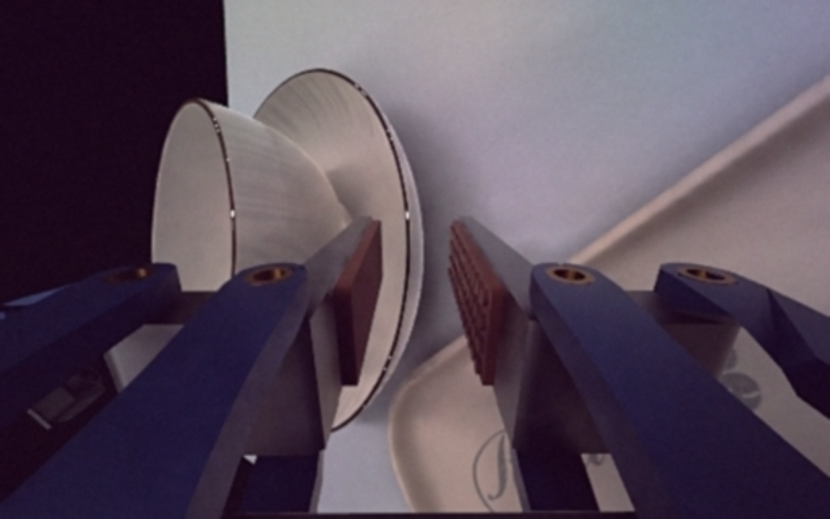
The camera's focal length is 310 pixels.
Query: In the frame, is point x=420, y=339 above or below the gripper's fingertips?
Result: below
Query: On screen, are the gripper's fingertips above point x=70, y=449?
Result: yes
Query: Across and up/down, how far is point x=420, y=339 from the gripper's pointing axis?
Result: 0.1 inches right, 2.2 inches down
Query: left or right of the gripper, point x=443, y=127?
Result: right
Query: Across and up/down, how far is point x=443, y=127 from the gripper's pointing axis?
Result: 0.5 inches right, 1.6 inches up
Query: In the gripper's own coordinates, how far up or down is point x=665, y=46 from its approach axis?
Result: 2.4 inches up
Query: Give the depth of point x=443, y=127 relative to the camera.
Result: 5.6 inches
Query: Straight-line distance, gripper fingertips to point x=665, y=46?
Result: 3.8 inches
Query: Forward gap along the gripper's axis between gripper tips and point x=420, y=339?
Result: 1.3 inches
